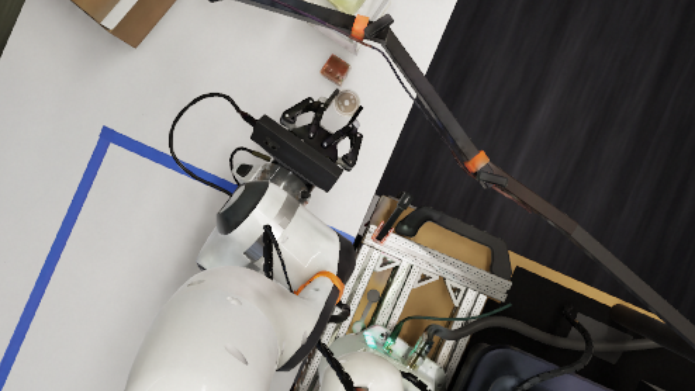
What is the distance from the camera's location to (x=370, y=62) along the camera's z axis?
42.04 inches

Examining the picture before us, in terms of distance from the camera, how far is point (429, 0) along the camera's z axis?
3.493ft

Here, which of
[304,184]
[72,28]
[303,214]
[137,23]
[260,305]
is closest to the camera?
[260,305]

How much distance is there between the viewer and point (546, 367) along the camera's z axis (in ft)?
2.804

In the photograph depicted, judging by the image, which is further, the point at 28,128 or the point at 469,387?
the point at 28,128

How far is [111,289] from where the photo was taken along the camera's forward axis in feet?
3.546

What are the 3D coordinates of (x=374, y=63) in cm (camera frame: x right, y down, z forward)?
(5.2, -24.9, 106.8)

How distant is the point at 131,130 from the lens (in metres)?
1.075

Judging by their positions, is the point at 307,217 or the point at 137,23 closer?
the point at 307,217

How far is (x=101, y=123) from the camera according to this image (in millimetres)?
1075

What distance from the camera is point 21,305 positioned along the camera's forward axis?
1.083 metres

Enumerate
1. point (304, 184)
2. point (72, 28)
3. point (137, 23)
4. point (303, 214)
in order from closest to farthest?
1. point (303, 214)
2. point (304, 184)
3. point (137, 23)
4. point (72, 28)

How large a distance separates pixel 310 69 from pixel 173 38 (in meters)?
0.268

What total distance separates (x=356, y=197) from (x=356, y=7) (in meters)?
0.347

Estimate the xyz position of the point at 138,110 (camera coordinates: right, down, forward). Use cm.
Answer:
(-39.8, -16.2, 107.4)

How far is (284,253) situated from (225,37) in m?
0.554

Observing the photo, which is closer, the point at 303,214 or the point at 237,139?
the point at 303,214

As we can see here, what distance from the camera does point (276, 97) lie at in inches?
42.17

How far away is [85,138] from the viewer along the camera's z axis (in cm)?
107.6

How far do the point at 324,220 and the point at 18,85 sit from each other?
639 millimetres

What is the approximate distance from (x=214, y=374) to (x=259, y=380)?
4.4 centimetres

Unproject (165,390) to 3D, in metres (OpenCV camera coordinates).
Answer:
(-0.121, 0.129, 0.380)

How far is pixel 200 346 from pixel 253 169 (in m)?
0.461
